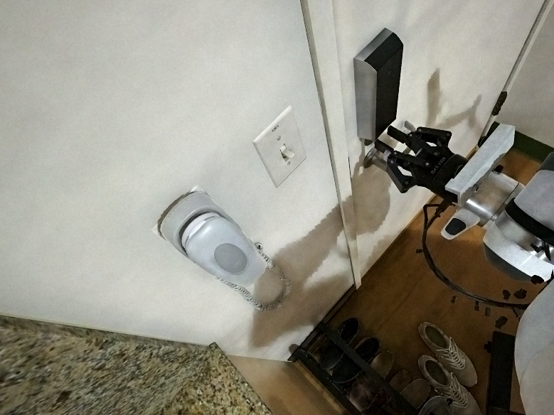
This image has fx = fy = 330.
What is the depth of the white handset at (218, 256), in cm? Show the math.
Actual size: about 5.6 cm
Edge pixels: (207, 271), (240, 231)
Size in the image = sqrt((240 - 207)^2 + (271 - 231)^2) = 52 px
Depth = focal length * actual size / size in the image = 330 * 5.6 / 52 = 35.5 cm
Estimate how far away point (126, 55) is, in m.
0.247
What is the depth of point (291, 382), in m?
1.089
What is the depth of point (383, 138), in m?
0.717
